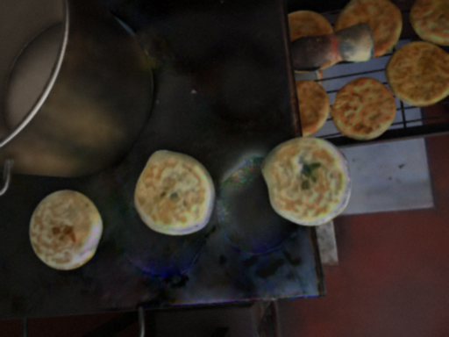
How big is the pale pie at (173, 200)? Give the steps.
Actual span ≈ 12.1 cm
Endpoints: (165, 234), (185, 154)
Apparent span = √((185 − 165)² + (234 − 154)²) = 82 px
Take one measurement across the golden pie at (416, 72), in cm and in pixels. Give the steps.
Actual span ≈ 12.2 cm
Endpoints: (416, 41), (416, 106)
Apparent span = 106 − 41 = 65 px
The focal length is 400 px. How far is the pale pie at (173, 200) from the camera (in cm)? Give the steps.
Distance = focal length × actual span / apparent span = 400 × 12.1 / 82 = 59.0 cm
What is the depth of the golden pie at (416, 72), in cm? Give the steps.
Distance = focal length × actual span / apparent span = 400 × 12.2 / 65 = 75.1 cm
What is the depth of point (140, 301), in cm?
61.3
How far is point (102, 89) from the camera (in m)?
0.486
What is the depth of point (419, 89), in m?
0.744
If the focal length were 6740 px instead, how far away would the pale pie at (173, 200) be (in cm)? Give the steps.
Distance = focal length × actual span / apparent span = 6740 × 12.1 / 82 = 994.6 cm
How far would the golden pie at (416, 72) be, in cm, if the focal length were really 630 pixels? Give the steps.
Distance = focal length × actual span / apparent span = 630 × 12.2 / 65 = 118.2 cm
